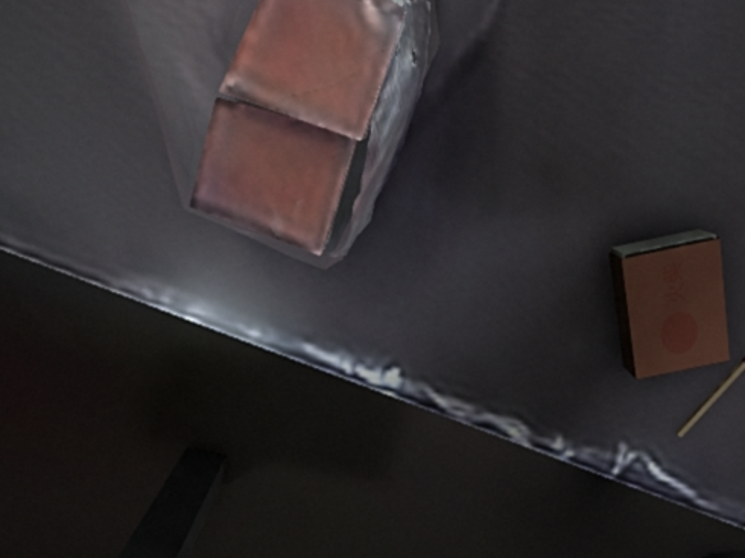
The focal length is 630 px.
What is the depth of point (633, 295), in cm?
22.5
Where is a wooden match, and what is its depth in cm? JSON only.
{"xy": [739, 365], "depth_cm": 24.7}
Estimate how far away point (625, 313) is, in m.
0.230
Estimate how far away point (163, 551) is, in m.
0.537
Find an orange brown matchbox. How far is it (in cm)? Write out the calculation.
Position in the image: (677, 321)
Opposite edges: (663, 237), (680, 370)
Span in pixels = √((680 − 663)² + (370 − 237)²) = 134 px
Actual span ≈ 5.0 cm
Distance from the camera = focal length × actual span ÷ span in pixels = 630 × 5.0 ÷ 134 = 23.5 cm
